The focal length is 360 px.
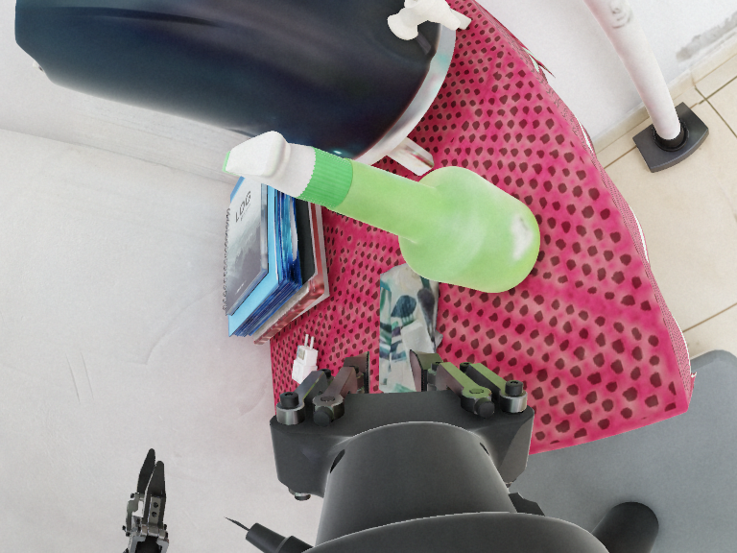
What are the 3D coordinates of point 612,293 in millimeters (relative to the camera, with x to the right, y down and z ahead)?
(168, 12, 212)

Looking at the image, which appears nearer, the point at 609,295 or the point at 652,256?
the point at 609,295

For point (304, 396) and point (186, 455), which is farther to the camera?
point (186, 455)

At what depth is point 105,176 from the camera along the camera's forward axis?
609 mm

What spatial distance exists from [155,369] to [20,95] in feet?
2.047

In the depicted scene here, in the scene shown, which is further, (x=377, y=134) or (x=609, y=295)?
(x=377, y=134)

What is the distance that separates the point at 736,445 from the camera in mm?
344

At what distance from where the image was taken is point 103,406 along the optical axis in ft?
1.481

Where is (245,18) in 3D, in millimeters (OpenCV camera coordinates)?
(-85, -179, 198)

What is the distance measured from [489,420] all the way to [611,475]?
0.693 meters

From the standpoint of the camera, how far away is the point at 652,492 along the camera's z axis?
0.449 meters

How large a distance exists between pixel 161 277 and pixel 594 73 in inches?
40.53

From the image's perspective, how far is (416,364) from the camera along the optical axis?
0.193 meters

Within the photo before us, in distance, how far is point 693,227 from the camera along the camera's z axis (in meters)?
0.647

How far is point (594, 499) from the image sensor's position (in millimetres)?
538

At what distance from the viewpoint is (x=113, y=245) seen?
575 mm

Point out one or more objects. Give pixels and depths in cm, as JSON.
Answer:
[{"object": "white charger plug", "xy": [303, 355], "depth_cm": 49.1}, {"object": "blue folder", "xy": [234, 321], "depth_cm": 58.1}, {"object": "grey spiral notebook", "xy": [238, 286], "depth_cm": 54.6}, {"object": "green spray bottle", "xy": [442, 206], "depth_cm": 22.1}, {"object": "white tube", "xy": [669, 132], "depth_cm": 62.5}, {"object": "black folder", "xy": [304, 241], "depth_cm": 49.7}]

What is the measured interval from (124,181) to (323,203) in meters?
0.688
